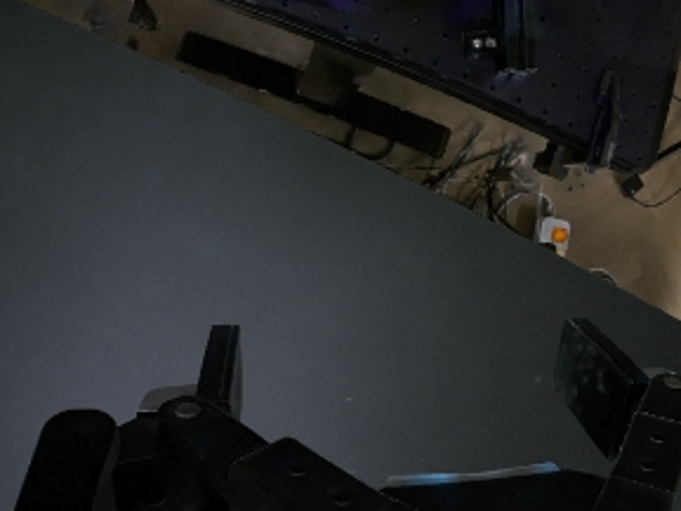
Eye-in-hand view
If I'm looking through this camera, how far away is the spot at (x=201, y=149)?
Close to 54.4 centimetres.
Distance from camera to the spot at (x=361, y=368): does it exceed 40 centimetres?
Yep.
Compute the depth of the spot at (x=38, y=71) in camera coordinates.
I'd estimate 51.7 centimetres.
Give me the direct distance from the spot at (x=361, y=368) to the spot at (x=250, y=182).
The distance is about 20.0 centimetres.
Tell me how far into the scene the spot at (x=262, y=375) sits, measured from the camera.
Maybe 56.8 centimetres.
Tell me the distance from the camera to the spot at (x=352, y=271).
The depth is 57.1 centimetres.
